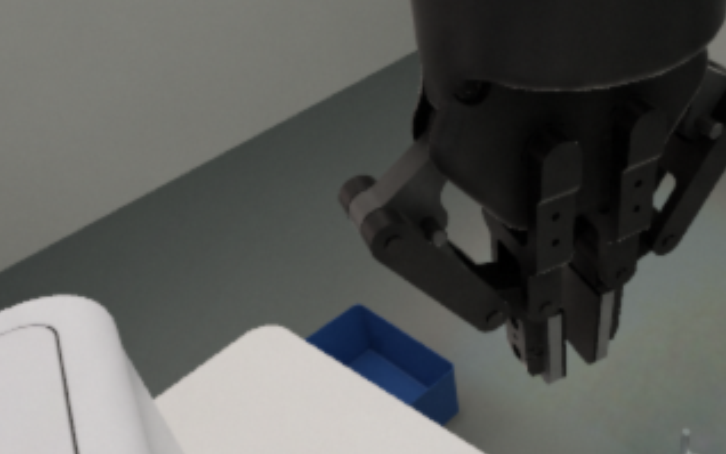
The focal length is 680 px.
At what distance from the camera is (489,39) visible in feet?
0.460

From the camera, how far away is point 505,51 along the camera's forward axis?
0.139m

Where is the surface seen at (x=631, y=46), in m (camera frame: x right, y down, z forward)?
(0.054, -0.036, 0.132)

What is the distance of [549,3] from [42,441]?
0.805ft

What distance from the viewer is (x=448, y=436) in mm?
633

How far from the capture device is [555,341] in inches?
8.63

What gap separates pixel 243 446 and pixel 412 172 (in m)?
0.579

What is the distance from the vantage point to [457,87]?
15.7 cm

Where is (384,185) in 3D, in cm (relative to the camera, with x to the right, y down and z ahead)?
(0.7, -1.0, 17.7)

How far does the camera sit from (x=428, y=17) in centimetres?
15.2

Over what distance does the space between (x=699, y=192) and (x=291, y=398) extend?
585 millimetres

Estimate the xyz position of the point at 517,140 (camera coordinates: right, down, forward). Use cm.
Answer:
(3.9, -2.1, 16.8)

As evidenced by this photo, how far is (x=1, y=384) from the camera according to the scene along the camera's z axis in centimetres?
31.0

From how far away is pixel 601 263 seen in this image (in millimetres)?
209

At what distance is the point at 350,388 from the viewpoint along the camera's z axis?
0.716 meters
